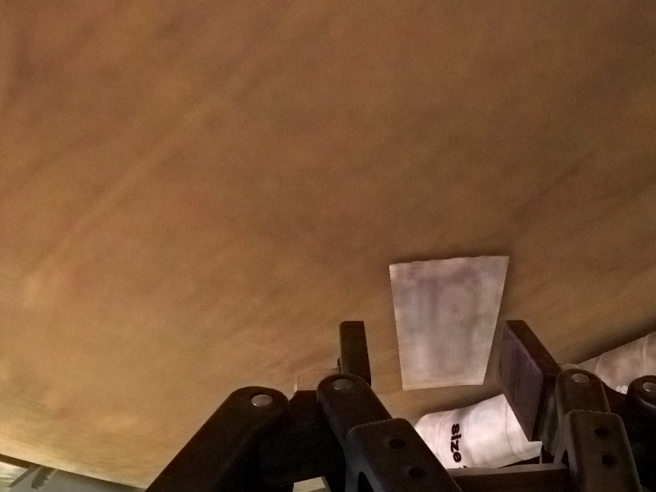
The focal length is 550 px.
1. Which is nearer to the fingertips of the gripper, the bandage strip or point (178, 443)?
the bandage strip
2. How far does the hand need to go straight ahead to be even with point (583, 298)?
approx. 11 mm
3. Where does point (583, 298) sit, left or right, with respect to the gripper?
right
4. Tell me the up/down offset of point (583, 298) relative to the end effector's line of sight in the wrist image.
up 12 mm
